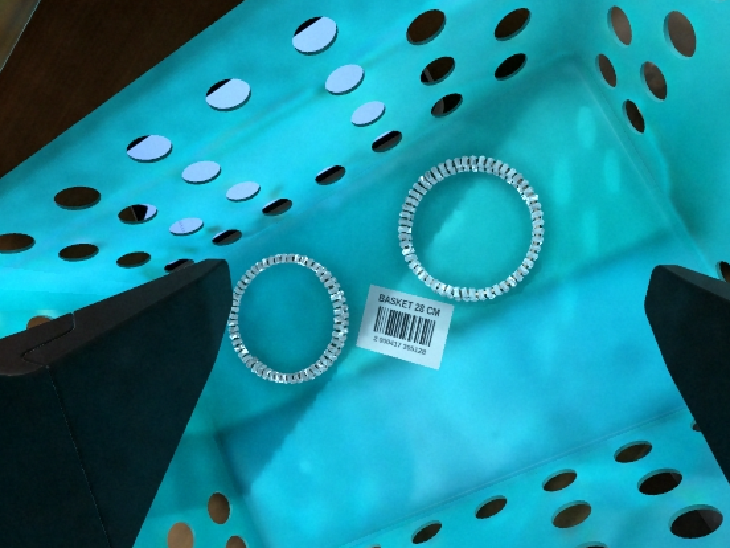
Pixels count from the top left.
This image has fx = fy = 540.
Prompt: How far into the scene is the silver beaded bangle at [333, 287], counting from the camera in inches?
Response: 10.0 inches.

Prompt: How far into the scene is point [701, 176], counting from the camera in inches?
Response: 7.3 inches.

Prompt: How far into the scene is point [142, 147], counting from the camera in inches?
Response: 11.7 inches.

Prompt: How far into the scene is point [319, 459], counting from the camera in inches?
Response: 10.5 inches.

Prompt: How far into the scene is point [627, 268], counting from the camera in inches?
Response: 8.9 inches.

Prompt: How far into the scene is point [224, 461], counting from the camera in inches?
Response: 11.1 inches.

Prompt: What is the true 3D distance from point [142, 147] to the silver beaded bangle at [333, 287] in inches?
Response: 5.4 inches.

